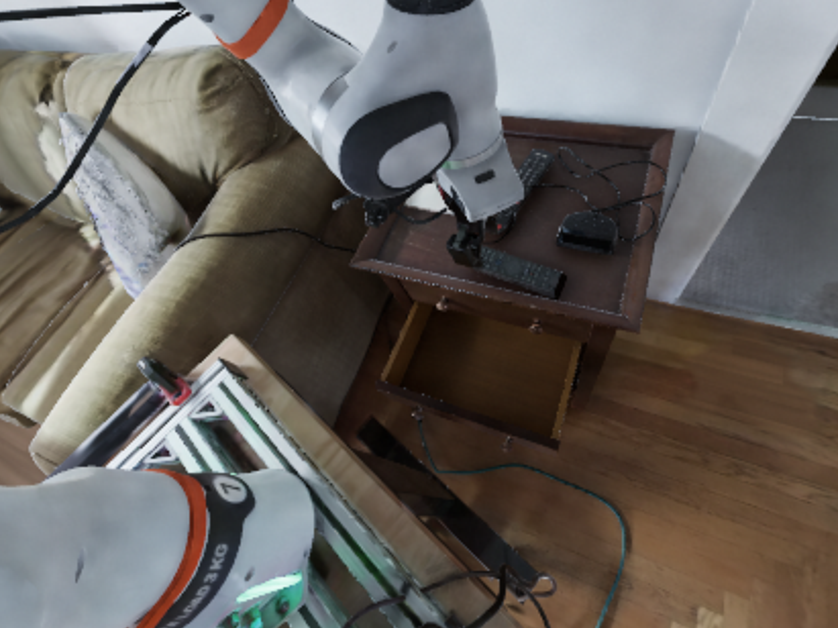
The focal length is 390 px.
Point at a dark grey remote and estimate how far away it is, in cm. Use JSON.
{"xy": [553, 288], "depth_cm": 63.8}
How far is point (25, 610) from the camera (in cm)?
15.9
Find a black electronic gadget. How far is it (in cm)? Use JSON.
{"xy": [602, 229], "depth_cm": 64.4}
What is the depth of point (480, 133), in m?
0.374
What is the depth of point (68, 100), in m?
1.002
